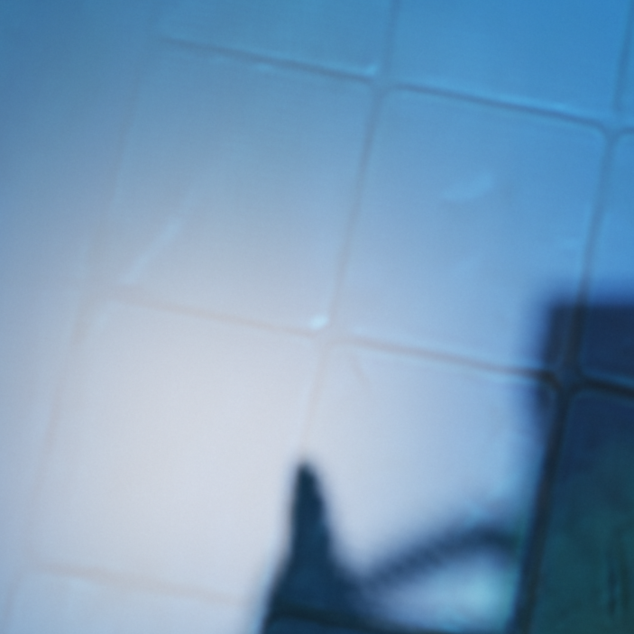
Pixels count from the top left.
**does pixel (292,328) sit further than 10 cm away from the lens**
Yep

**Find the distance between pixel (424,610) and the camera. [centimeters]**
22.7

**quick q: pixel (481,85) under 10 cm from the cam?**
Nope

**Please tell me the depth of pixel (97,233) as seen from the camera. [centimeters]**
24.2

